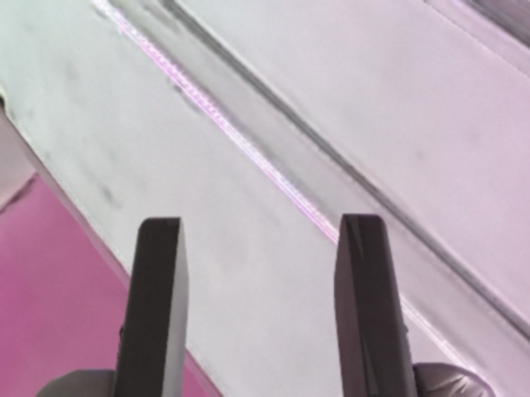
[request] need to line the fingers up with the spot at pixel column 80, row 217, which way, left or right? Tell me briefly.
[reply] Should be left.
[request] How far must the end effector move forward until its tips are level with the spot at pixel column 137, row 174? Tell me briefly.
[reply] 178 mm more.
[request] Along the approach direction, how far is the spot at pixel column 80, row 217 past the fingertips? Tell me briefly.
[reply] Close to 162 mm.
[request] Robot, how far are your fingertips from the spot at pixel column 302, row 84? Answer in a sentence.
[reply] The gap is 278 mm.
